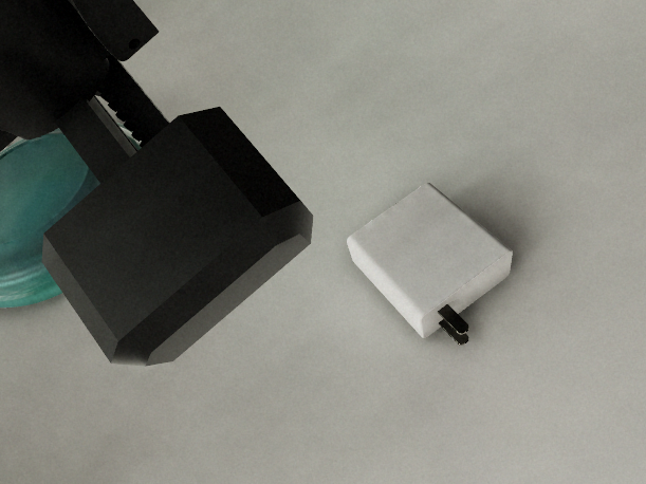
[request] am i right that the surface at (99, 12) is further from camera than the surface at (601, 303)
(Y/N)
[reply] N
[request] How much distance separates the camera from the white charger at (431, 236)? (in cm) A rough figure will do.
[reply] The camera sees the white charger at (431, 236) at a depth of 26 centimeters.
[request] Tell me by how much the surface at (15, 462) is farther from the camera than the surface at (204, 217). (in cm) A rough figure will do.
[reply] From the camera, the surface at (15, 462) is more distant than the surface at (204, 217) by 15 centimeters.
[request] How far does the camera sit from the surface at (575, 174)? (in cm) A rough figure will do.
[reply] In camera coordinates, the surface at (575, 174) has a depth of 29 centimeters.
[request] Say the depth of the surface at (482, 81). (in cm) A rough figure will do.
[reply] The surface at (482, 81) appears at a camera distance of 35 centimeters.
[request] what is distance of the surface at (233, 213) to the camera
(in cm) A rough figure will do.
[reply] The surface at (233, 213) appears at a camera distance of 12 centimeters.
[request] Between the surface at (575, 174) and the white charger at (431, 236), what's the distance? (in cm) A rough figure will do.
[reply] The straight-line distance between the surface at (575, 174) and the white charger at (431, 236) is 10 centimeters.
